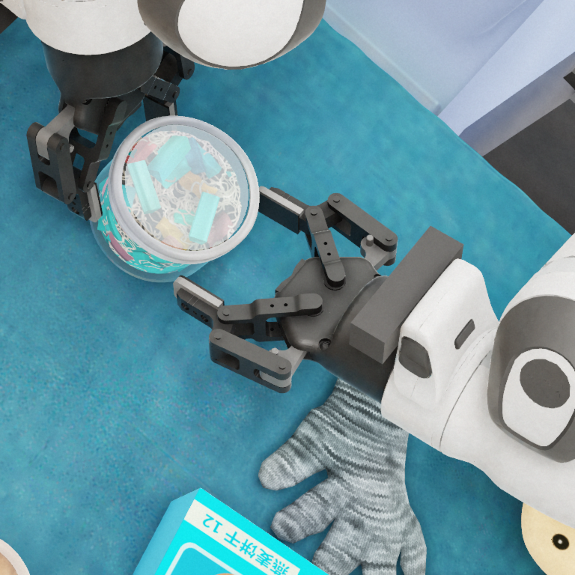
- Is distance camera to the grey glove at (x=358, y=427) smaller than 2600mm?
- yes
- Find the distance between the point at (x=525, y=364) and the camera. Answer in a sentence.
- I'd estimate 1058mm.
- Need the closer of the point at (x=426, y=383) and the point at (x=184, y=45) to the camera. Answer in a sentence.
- The point at (x=184, y=45) is the nearer one.
